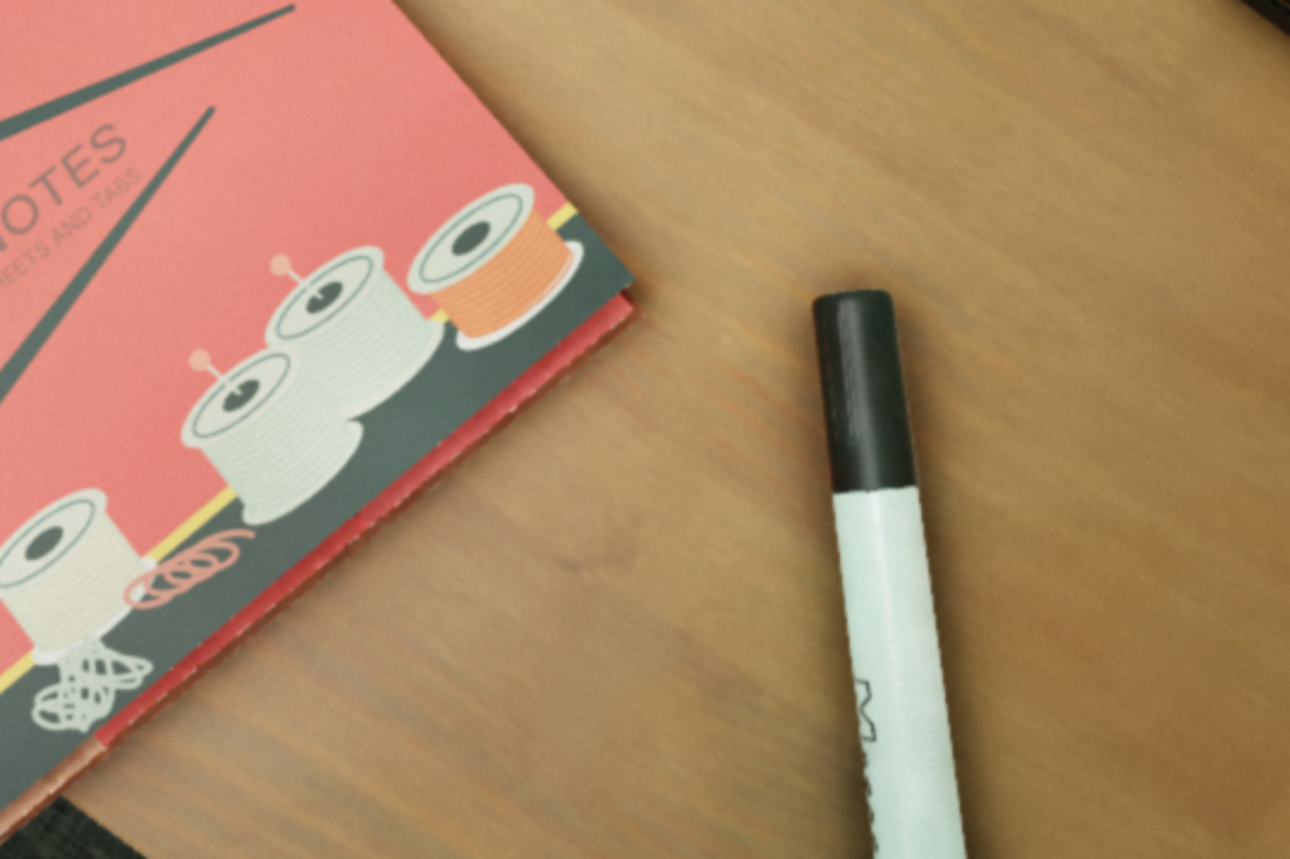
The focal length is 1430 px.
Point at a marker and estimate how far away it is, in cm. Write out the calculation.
Position in the image: (893, 573)
Edge pixels: (854, 686), (942, 675)
Size in the image = √((942 - 854)² + (686 - 675)²) = 89 px
Physical size ≈ 1.5 cm
Depth = focal length · physical size / size in the image = 1430 · 1.5 / 89 = 24.1 cm
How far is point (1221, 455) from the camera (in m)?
0.26
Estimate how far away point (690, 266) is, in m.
0.26
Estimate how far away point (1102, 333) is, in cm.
26.0
